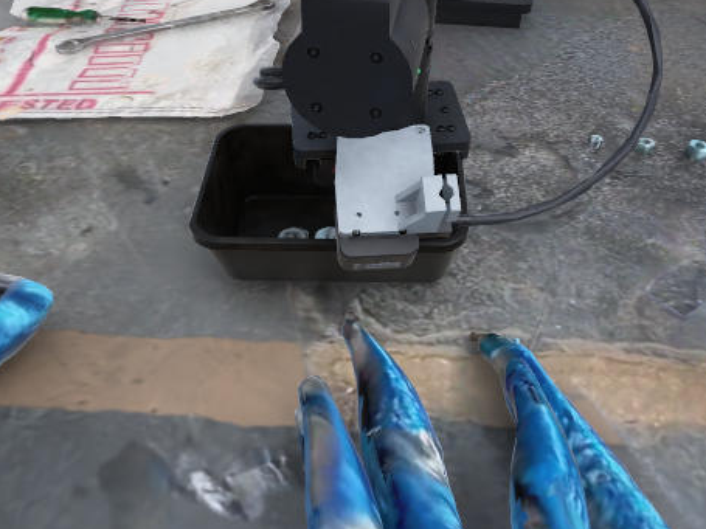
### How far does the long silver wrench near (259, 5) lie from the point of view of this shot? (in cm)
76.4

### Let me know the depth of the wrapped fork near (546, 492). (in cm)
31.6

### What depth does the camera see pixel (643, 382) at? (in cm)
42.6

